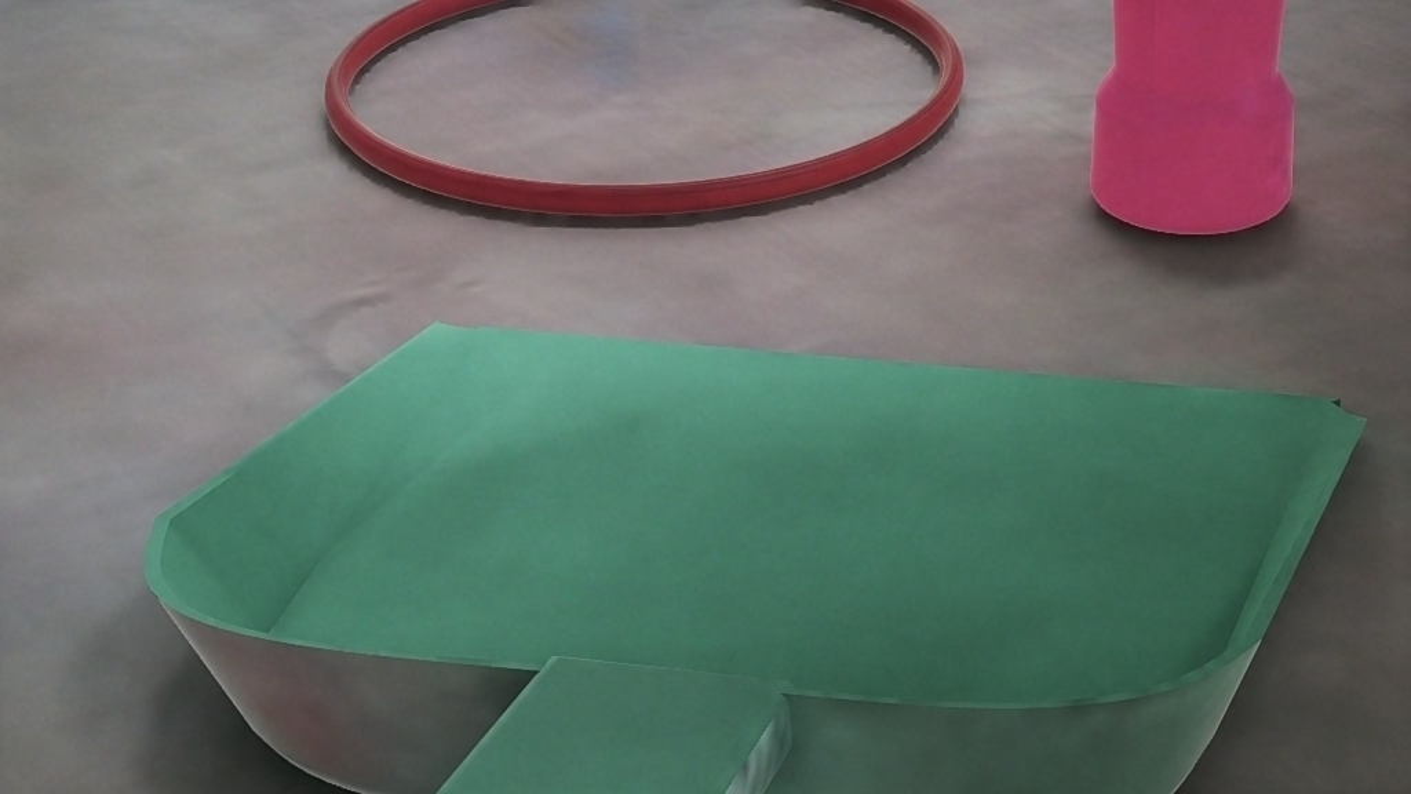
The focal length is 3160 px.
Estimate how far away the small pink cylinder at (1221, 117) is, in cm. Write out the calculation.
Real size ~ 3.2 cm
Endpoints: (1094, 117), (1293, 117)
Size in the image = 1293 - 1094 = 199 px
Depth = focal length * real size / size in the image = 3160 * 3.2 / 199 = 50.8 cm
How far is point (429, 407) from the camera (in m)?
0.46
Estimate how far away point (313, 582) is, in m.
0.41
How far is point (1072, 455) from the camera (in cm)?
44.1
